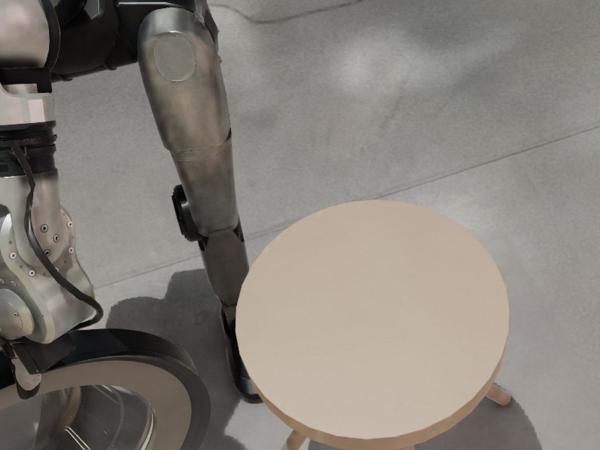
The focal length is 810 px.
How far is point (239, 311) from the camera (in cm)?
101.3
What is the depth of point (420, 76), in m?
1.879
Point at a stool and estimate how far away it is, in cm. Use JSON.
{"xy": [422, 309], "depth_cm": 99.8}
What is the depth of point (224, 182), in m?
1.084
